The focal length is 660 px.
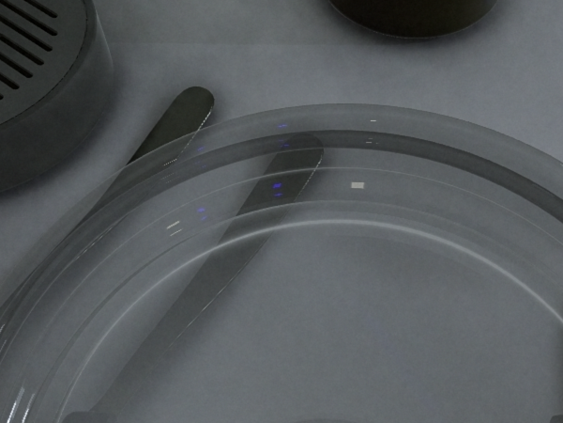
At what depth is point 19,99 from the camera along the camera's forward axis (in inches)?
9.08

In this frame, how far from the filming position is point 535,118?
258mm

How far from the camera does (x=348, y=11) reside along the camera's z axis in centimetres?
28.3

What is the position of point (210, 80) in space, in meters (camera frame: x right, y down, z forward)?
(-0.028, -0.053, 0.275)

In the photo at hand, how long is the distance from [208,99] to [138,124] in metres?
0.029

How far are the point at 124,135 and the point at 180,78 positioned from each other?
0.116 feet

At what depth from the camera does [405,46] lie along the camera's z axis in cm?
28.3

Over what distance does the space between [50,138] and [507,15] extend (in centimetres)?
19.7

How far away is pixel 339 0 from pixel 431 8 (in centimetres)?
4.0

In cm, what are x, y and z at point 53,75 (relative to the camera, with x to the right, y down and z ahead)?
(-7.9, -4.7, 23.6)

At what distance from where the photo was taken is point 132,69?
10.99 inches

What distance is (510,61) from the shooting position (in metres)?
0.276

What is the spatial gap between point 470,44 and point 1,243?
20.1 cm

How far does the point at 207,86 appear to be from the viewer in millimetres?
273

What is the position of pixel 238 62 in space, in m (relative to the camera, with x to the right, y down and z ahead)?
(-0.017, -0.061, 0.280)

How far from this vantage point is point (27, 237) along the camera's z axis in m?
0.235

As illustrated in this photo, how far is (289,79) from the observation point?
27.4cm
